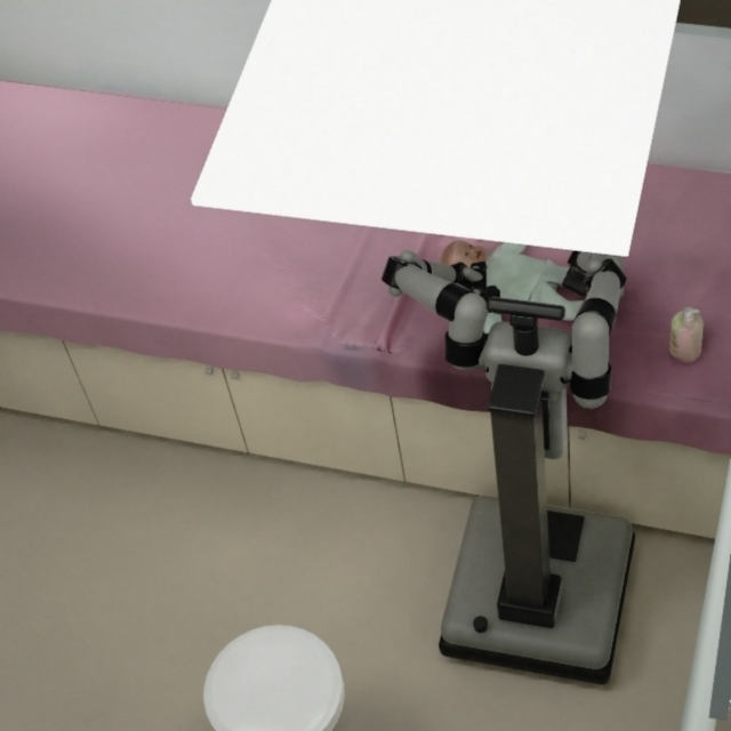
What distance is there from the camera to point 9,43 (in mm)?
5154

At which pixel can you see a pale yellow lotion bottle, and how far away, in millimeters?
[684, 329], 4240 millimeters

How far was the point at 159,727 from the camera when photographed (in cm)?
470.3

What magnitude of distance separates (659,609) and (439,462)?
2.504 feet

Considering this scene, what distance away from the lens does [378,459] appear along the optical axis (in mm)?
4932

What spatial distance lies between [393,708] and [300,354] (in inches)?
40.89

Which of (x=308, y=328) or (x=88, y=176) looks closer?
(x=308, y=328)

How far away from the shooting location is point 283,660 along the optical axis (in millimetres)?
4135

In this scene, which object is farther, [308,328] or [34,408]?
[34,408]

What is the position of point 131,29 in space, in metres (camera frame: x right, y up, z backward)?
(-0.700, 1.009, -4.941)

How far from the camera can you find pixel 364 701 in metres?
4.68

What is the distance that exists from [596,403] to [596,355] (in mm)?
144

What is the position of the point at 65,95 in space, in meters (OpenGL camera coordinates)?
(-0.948, 0.854, -5.209)

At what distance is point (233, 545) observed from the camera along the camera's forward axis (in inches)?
198.03

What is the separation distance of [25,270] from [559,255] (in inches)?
60.70

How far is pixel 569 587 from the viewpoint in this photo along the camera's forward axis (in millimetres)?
4606

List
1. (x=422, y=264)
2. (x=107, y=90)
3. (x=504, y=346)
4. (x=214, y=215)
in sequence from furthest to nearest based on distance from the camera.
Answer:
1. (x=107, y=90)
2. (x=214, y=215)
3. (x=422, y=264)
4. (x=504, y=346)

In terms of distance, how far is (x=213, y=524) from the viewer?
5082 millimetres
